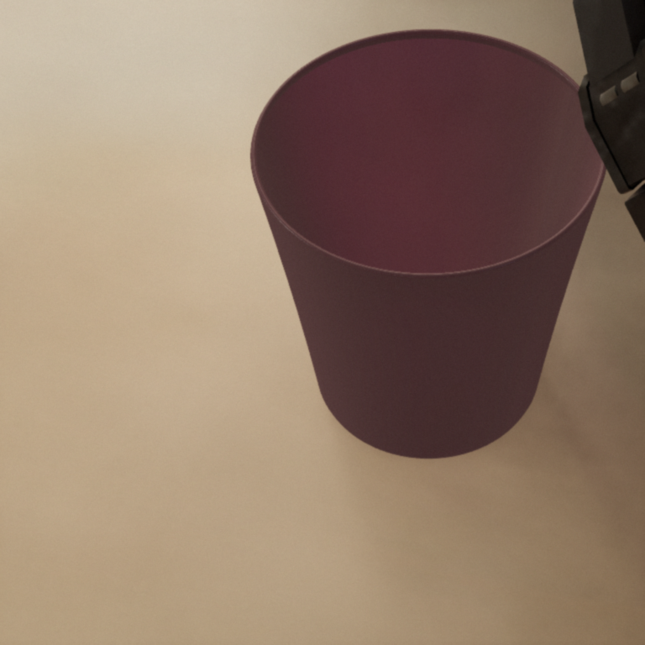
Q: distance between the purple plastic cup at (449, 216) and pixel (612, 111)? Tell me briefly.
The distance is about 13.4 centimetres.
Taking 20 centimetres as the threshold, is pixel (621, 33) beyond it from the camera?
Yes.
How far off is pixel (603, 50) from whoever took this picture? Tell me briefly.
Roughly 30.0 centimetres from the viewpoint.
